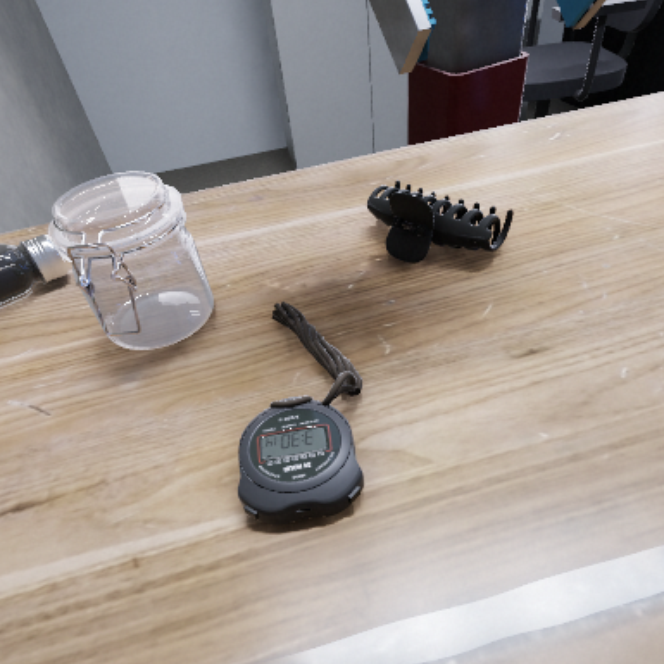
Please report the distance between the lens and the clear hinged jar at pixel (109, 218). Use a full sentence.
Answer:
The camera depth at the clear hinged jar at pixel (109, 218) is 0.285 metres.
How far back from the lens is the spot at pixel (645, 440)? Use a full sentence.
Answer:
From the viewpoint of this photo, the spot at pixel (645, 440) is 0.237 metres away.
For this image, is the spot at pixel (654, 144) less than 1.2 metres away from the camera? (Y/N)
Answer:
Y
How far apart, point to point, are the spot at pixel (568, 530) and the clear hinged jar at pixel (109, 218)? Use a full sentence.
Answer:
The spot at pixel (568, 530) and the clear hinged jar at pixel (109, 218) are 0.280 metres apart.
